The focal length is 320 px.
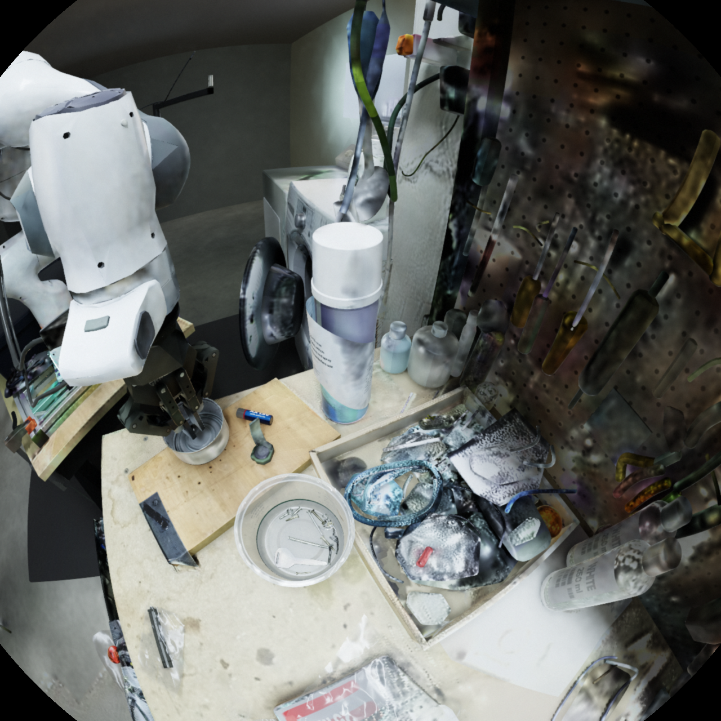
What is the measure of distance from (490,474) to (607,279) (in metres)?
0.247

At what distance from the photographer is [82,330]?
150 mm

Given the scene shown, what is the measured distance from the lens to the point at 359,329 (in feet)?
1.020

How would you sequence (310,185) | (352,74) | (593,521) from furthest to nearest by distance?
(310,185) → (593,521) → (352,74)

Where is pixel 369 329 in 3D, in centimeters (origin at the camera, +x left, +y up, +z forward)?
(-0.9, 3.2, 32.1)

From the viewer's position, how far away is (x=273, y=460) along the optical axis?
1.181 feet

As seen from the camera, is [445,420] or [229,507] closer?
[229,507]

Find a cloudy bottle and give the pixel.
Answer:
[444,346]

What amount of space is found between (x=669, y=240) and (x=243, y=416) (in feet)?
1.697

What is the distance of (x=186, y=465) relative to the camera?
341 millimetres

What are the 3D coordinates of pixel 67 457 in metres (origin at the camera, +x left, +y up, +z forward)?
(0.757, -0.251, 0.540)

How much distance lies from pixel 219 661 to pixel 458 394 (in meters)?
0.454

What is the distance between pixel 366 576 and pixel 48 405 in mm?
877

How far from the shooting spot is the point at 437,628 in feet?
0.774

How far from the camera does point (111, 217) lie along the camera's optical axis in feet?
0.439

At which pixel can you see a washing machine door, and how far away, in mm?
[267,325], 1097 mm

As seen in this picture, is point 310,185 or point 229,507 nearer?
point 229,507

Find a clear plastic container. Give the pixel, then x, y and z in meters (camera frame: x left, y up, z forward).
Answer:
(262, 516), at (0.110, -0.175, 0.314)

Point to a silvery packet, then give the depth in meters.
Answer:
(501,450), 0.348 meters

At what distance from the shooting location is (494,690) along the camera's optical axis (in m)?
0.180

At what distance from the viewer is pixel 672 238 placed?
15.2 cm
